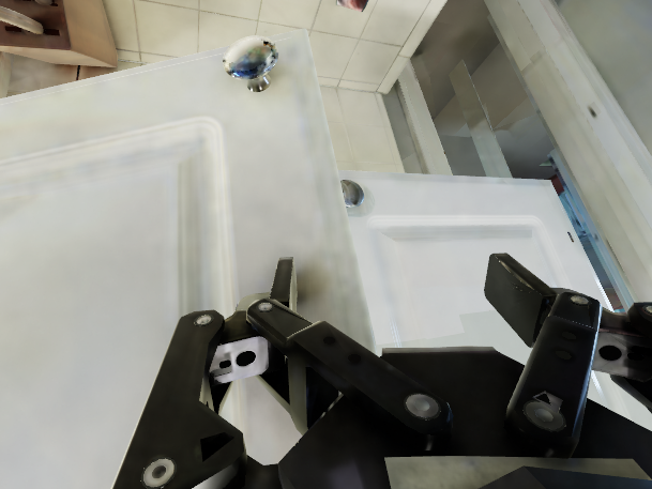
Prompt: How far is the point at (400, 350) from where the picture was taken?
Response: 4.0in

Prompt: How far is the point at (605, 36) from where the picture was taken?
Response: 53.2in

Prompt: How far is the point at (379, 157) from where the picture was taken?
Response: 33.0in

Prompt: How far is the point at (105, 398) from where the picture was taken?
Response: 6.1in

